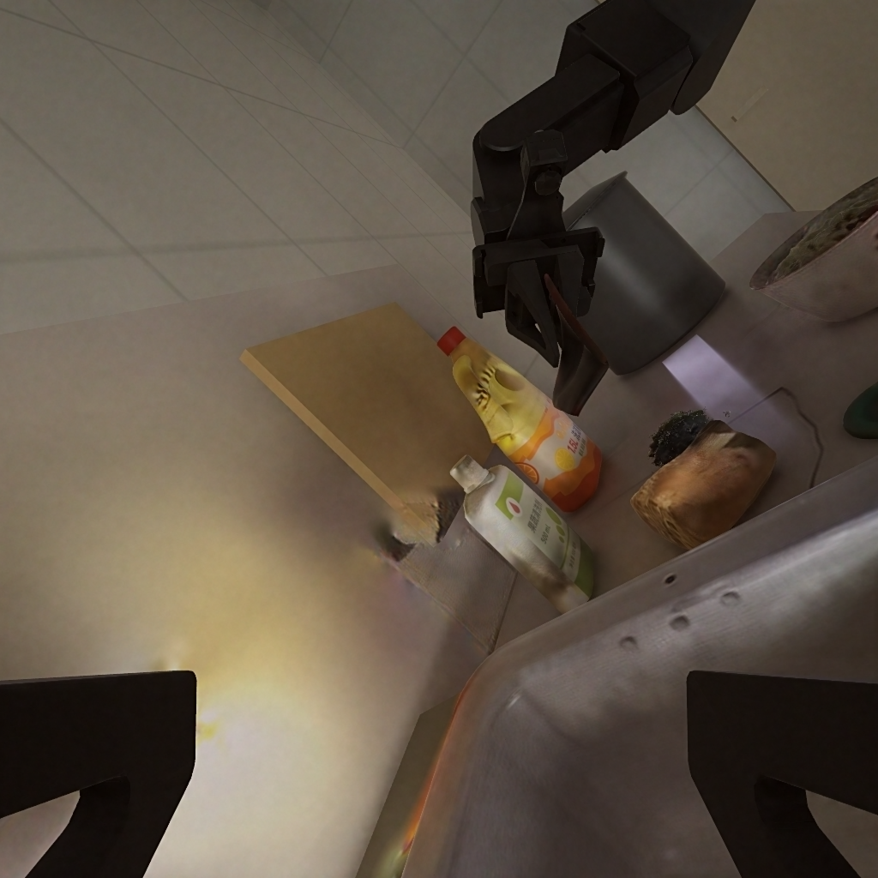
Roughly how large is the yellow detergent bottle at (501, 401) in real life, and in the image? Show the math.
True span ≈ 26.4 cm
Opposite edges: (451, 352), (594, 492)
Span in the image = √((594 − 451)² + (492 − 352)²) = 200 px
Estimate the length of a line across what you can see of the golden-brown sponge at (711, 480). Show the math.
True span ≈ 10.1 cm
Opposite edges: (658, 534), (754, 438)
Span in the image = √((754 − 658)² + (534 − 438)²) = 136 px
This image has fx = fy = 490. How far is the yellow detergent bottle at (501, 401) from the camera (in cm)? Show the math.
Distance from the camera = focal length × true span ÷ span in the image = 490 × 26.4 ÷ 200 = 64.7 cm
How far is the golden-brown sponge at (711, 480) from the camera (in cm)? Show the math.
Distance from the camera = focal length × true span ÷ span in the image = 490 × 10.1 ÷ 136 = 36.4 cm
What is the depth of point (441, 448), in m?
0.666
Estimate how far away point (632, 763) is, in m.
0.303
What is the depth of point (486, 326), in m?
1.180
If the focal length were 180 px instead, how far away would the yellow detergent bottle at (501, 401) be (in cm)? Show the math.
Distance from the camera = focal length × true span ÷ span in the image = 180 × 26.4 ÷ 200 = 23.8 cm
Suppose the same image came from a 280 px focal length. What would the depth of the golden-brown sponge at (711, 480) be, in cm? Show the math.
Distance from the camera = focal length × true span ÷ span in the image = 280 × 10.1 ÷ 136 = 20.8 cm
